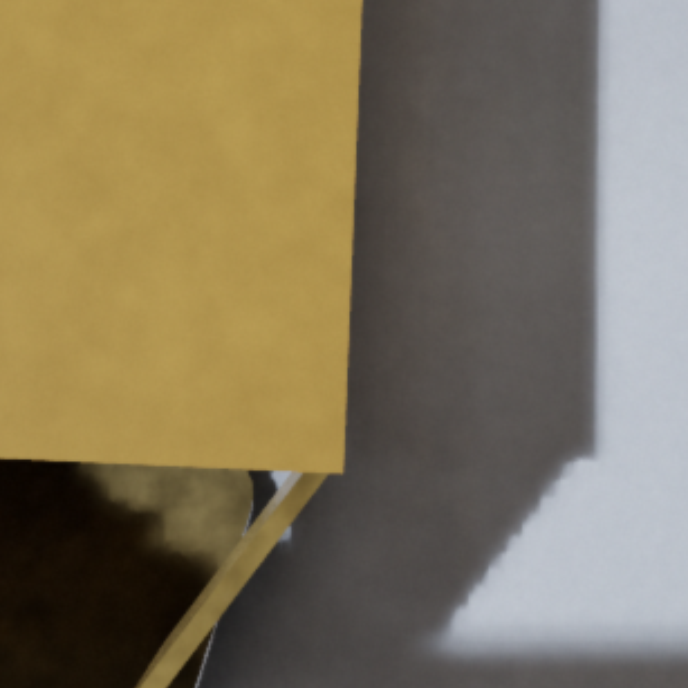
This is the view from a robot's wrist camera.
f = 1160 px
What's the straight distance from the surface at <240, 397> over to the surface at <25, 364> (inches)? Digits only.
0.5
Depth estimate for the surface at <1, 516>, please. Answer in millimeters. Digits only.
99
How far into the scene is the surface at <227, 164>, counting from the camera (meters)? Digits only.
0.067
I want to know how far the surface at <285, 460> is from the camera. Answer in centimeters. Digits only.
6.6
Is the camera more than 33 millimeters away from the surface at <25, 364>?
yep
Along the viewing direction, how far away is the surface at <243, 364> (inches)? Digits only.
2.6
